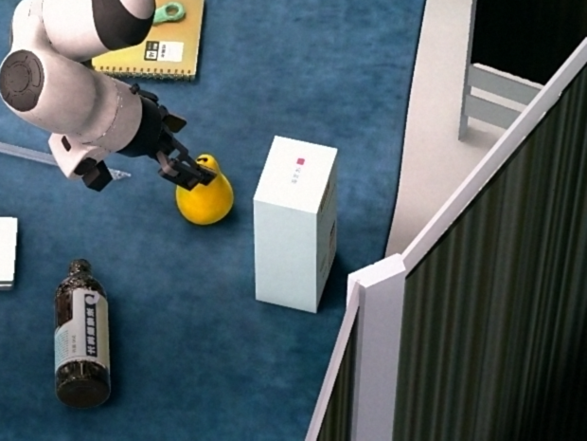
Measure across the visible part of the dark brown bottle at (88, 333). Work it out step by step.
Actual size ≈ 6.5 cm
Edge pixels: (55, 334), (108, 333)
Size in the image = sqrt((108 - 55)^2 + (334 - 333)^2) = 53 px
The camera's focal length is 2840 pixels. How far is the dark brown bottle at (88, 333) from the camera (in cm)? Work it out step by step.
Distance = focal length * actual size / size in the image = 2840 * 6.5 / 53 = 348.3 cm
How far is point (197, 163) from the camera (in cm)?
348.8
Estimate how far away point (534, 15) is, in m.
4.371
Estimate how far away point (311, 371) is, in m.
3.483
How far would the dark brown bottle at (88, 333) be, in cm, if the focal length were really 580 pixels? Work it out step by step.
Distance = focal length * actual size / size in the image = 580 * 6.5 / 53 = 71.1 cm
